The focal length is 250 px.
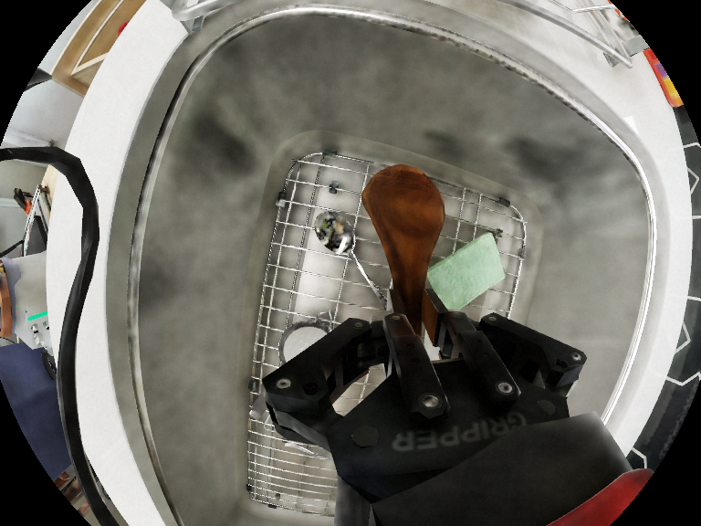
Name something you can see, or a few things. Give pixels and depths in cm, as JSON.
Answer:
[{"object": "green sponge", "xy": [457, 273], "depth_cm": 30.1}, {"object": "sink bottom grid", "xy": [284, 195], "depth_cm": 30.0}, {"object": "metal spoon", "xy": [341, 239], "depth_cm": 30.6}]

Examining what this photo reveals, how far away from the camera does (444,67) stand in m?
0.135

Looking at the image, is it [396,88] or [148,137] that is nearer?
[148,137]

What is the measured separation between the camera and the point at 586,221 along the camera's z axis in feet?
0.703

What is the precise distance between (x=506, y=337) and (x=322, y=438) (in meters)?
0.090

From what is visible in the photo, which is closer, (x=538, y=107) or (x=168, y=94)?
(x=168, y=94)

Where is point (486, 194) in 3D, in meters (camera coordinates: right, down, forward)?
(0.195, -0.098, 0.319)

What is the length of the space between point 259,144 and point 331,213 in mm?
111

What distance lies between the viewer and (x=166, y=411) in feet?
0.471

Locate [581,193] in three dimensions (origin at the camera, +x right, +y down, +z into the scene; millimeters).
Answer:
(274, -83, 204)

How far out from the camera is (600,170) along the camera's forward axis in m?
0.159

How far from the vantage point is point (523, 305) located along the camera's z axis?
0.317m

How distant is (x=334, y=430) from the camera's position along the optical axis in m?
0.062

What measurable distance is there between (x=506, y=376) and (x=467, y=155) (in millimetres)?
258

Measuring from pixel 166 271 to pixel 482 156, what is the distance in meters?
0.317

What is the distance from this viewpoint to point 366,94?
19.2 cm

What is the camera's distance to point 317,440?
0.067 meters

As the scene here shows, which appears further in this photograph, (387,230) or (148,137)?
(387,230)
